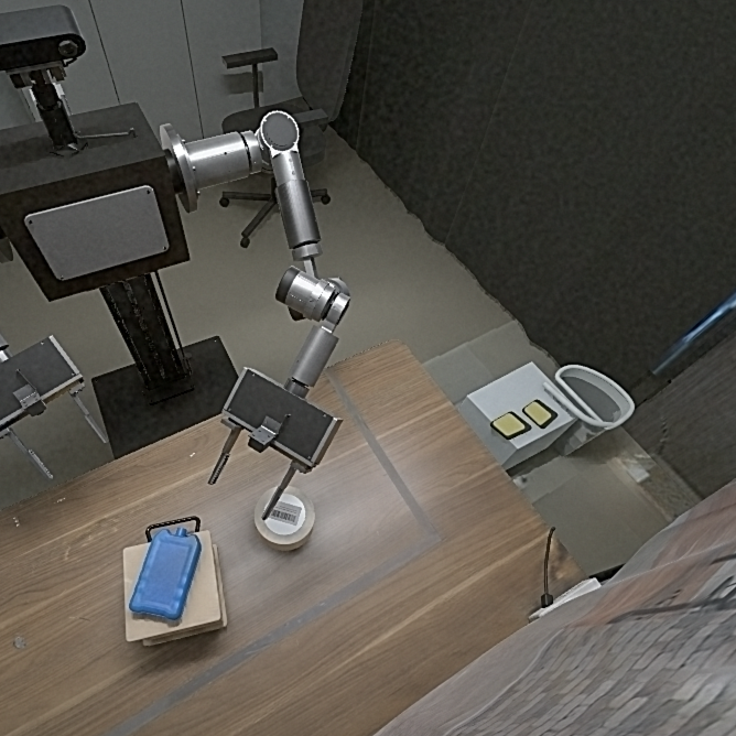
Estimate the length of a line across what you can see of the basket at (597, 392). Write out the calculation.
Real size ~ 28.5 cm
Edges: (561, 368), (598, 435)
Size in the image = sqrt((598 - 561)**2 + (435 - 368)**2) = 77 px
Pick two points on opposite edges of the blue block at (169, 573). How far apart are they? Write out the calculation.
Real size ~ 8.6 cm
Edges: (142, 565), (192, 580)
Size in the image = sqrt((192 - 142)**2 + (580 - 565)**2) = 52 px
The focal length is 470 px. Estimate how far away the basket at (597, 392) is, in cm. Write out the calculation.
Distance from the camera = focal length * real size / size in the image = 470 * 28.5 / 77 = 174.0 cm
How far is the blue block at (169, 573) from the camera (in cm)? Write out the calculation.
Distance from the camera = focal length * real size / size in the image = 470 * 8.6 / 52 = 77.7 cm
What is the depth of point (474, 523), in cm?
97.1
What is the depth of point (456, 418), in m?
1.096
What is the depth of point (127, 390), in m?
1.731
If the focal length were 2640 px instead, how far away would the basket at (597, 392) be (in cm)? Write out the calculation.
Distance from the camera = focal length * real size / size in the image = 2640 * 28.5 / 77 = 977.1 cm
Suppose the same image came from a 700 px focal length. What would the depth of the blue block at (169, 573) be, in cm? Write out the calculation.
Distance from the camera = focal length * real size / size in the image = 700 * 8.6 / 52 = 115.8 cm
